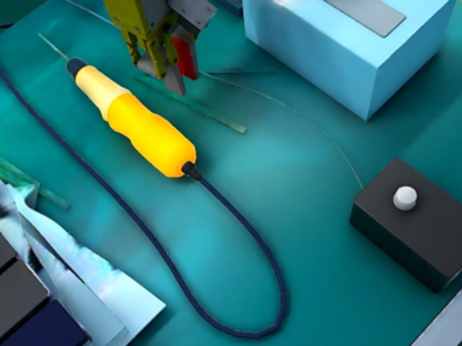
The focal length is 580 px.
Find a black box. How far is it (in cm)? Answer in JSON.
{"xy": [431, 231], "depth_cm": 51.4}
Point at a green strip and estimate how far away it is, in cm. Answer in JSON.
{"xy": [197, 106], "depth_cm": 65.3}
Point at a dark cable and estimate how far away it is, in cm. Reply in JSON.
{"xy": [169, 261], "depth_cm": 56.8}
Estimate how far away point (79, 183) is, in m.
0.624
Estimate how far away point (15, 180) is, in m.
0.630
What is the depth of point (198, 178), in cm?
58.6
